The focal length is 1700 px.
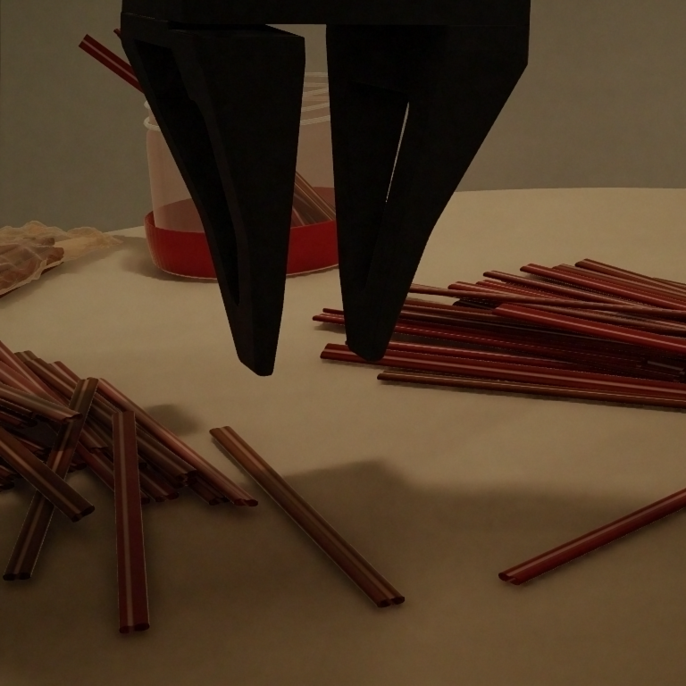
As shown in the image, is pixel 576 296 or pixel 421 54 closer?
pixel 421 54

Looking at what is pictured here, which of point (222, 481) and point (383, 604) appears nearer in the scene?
point (383, 604)

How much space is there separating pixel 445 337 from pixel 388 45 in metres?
0.177

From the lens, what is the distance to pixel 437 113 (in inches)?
13.38

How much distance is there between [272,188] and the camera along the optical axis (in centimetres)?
33.3

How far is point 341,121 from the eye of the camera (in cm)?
38.4

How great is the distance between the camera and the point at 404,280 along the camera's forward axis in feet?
1.185

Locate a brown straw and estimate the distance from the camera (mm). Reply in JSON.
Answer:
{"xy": [255, 468], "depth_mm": 426}

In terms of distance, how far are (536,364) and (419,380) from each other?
36 millimetres

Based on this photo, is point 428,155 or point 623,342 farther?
point 623,342

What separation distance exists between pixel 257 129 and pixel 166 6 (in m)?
0.030

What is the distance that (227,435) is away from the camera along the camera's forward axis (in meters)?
0.454

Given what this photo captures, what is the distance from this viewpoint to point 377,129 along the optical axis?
0.384 meters

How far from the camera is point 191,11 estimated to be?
1.033 ft

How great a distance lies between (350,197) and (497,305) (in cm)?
18.4

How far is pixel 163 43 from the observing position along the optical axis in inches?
13.23

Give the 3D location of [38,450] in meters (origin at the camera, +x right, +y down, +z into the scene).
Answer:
(-0.080, 0.028, 0.451)

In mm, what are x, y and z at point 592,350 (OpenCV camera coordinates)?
(72, 2, 490)
